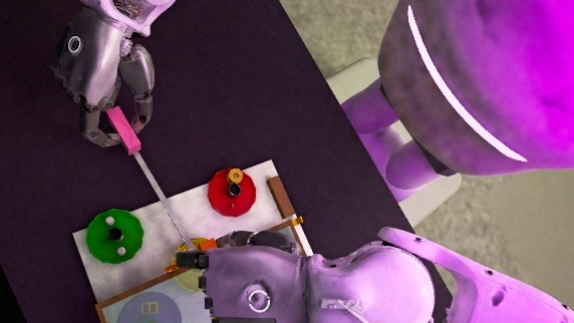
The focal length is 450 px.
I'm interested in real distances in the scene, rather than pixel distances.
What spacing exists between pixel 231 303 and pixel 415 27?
0.375 meters

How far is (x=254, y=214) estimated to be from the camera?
697mm

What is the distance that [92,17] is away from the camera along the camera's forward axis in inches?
20.65

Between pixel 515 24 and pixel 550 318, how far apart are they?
0.256 metres

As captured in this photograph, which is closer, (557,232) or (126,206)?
(126,206)

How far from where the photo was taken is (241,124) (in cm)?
74.0

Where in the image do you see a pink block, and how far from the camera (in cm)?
(122, 125), 61.3 cm

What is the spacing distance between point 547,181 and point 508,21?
1729 mm

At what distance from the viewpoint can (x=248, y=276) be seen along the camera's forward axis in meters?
0.417

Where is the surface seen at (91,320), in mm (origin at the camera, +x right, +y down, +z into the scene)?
(-258, 210, 594)

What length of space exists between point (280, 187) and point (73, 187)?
0.985 feet

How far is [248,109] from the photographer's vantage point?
0.752 metres

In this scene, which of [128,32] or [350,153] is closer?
[128,32]

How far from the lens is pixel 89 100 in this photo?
53.3cm

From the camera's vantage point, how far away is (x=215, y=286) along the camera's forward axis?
0.424m

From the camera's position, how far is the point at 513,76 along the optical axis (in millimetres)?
439

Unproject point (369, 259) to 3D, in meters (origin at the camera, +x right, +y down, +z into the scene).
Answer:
(0.069, 0.082, 0.378)

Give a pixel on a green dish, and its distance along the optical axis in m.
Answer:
(110, 232), 0.612 m

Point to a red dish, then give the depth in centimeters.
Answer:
[225,193], 68.9 centimeters

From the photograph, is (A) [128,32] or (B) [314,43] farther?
(B) [314,43]
